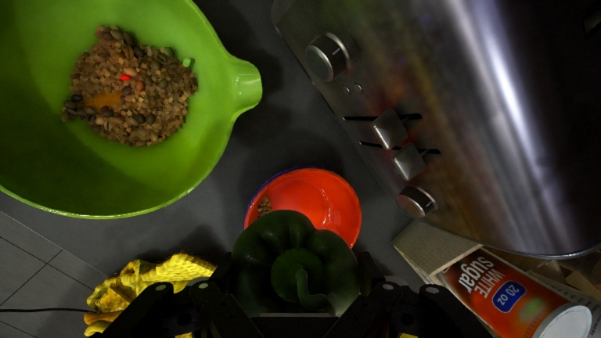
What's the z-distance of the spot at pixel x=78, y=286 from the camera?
1.12 metres
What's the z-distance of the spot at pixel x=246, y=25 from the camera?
0.28 metres
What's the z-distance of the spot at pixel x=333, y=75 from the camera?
0.20 metres
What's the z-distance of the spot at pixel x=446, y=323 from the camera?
0.11 metres
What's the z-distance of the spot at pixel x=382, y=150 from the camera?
0.27 metres
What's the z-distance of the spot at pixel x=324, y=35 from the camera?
0.20 metres
